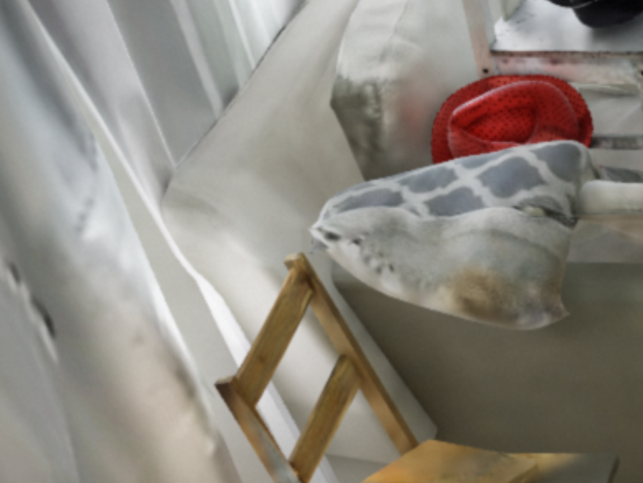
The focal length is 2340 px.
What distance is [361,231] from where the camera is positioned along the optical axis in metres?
3.323

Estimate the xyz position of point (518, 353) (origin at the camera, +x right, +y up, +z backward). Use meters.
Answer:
(0.294, -0.167, -3.485)

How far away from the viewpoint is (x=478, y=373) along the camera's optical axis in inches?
140.08

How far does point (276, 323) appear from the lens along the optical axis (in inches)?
130.28

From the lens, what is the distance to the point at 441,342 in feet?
11.629

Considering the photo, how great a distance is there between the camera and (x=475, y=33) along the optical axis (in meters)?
3.541

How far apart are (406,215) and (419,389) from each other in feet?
1.395

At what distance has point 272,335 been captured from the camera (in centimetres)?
329.9

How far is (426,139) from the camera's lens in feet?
11.835

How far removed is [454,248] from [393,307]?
310mm

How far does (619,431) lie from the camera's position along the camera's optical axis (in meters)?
3.520

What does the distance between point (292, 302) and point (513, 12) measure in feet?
2.056

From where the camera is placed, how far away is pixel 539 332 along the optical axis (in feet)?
11.256

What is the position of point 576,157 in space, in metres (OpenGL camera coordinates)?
(0.362, 0.119, -3.320)

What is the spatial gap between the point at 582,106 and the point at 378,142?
319 mm

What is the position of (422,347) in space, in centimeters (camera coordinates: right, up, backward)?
(15.5, -16.1, -357.1)

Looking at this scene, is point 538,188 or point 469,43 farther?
point 469,43

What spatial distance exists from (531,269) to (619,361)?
29.1cm

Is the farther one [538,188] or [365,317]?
[365,317]

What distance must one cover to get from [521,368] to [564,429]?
0.442ft

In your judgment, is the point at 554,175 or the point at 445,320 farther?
the point at 445,320
